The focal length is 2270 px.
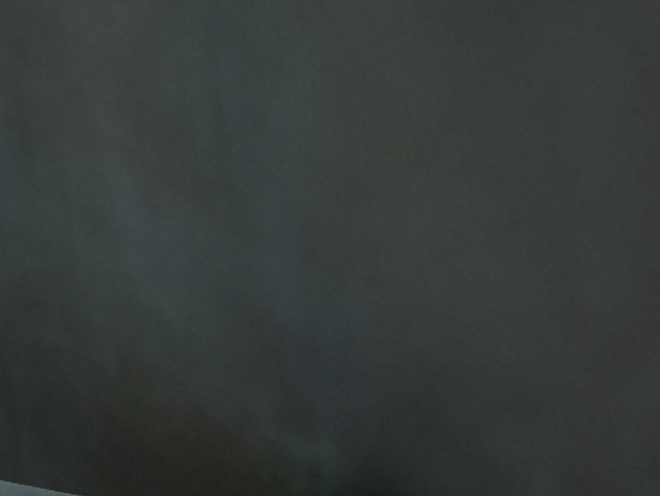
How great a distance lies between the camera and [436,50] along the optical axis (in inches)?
19.77

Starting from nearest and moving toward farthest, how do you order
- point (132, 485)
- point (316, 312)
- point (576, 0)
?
1. point (576, 0)
2. point (316, 312)
3. point (132, 485)

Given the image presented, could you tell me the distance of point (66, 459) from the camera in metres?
0.670

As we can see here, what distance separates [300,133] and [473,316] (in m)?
0.060

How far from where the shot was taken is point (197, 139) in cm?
56.6

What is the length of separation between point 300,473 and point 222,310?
0.050 metres

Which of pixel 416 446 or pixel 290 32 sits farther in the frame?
pixel 416 446

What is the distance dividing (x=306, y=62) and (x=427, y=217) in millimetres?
46

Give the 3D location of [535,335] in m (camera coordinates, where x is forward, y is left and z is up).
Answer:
(0.526, -0.047, -0.020)

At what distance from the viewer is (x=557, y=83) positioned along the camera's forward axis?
1.592 feet

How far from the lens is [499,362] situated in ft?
1.762

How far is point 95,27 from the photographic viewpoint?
1.868 ft

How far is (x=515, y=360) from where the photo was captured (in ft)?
1.751

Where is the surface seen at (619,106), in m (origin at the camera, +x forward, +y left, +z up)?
(0.478, -0.061, 0.030)

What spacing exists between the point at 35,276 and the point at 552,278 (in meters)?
0.181

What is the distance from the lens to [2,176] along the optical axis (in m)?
0.623

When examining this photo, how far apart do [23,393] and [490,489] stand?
0.169 meters

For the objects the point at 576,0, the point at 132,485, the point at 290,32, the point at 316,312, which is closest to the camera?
the point at 576,0

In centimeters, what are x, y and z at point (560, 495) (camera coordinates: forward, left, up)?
(54.6, -5.5, -5.9)

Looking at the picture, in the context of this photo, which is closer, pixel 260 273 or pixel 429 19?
pixel 429 19

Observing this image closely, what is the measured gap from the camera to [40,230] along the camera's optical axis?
62.4 cm

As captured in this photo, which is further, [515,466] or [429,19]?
[515,466]
